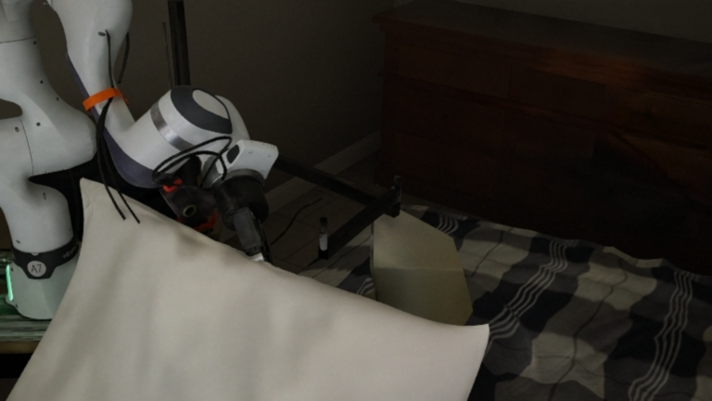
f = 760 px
Which sits in front relative to the camera, the surface at [65, 72] or the surface at [259, 171]? Tell me briefly.
The surface at [259, 171] is in front.
Which sits in front relative to the camera, the surface at [330, 261] or the surface at [8, 174]? Tell me briefly.
The surface at [8, 174] is in front.
Which sits in front relative to the camera, the surface at [98, 84] or the surface at [382, 235]? Tell me briefly.
The surface at [98, 84] is in front.
What distance separates the surface at [45, 213] from the camera? (in metres) Tell me briefly.
About 1.40 m.
Find the real distance, not the image one, between the surface at [65, 72] and the surface at [8, 174]. (in metres) Tell me briefly.
About 1.18 m.
